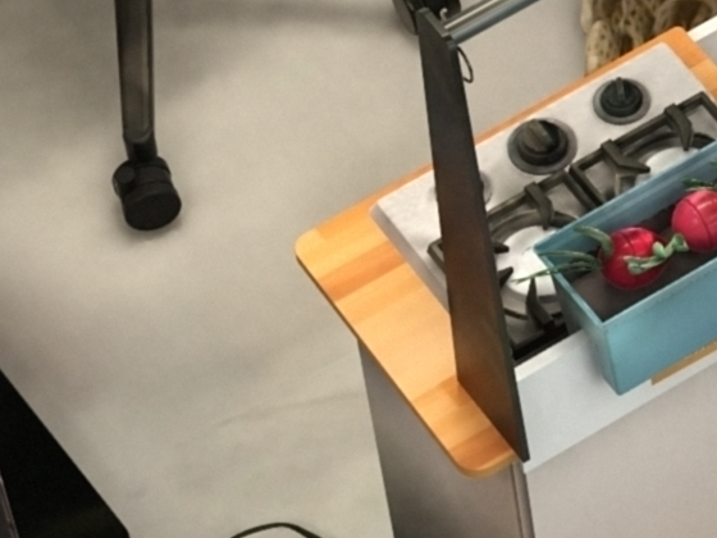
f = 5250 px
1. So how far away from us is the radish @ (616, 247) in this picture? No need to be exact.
The radish @ (616, 247) is at a depth of 14 feet.
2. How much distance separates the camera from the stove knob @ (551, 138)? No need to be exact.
The stove knob @ (551, 138) sits 14 feet from the camera.
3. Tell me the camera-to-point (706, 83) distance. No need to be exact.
Point (706, 83) sits 15 feet from the camera.
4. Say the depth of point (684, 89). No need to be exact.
The depth of point (684, 89) is 15 feet.
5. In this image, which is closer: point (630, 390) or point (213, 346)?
Of point (213, 346) and point (630, 390), the one nearer the lens is point (630, 390).
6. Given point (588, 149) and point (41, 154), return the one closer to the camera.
In this photo, of point (588, 149) and point (41, 154), the one closer to the camera is point (588, 149).
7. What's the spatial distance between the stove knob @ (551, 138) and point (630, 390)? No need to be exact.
As the crow flies, the stove knob @ (551, 138) to point (630, 390) is 1 foot.
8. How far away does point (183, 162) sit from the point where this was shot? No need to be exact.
The z-distance from the camera to point (183, 162) is 17 feet.
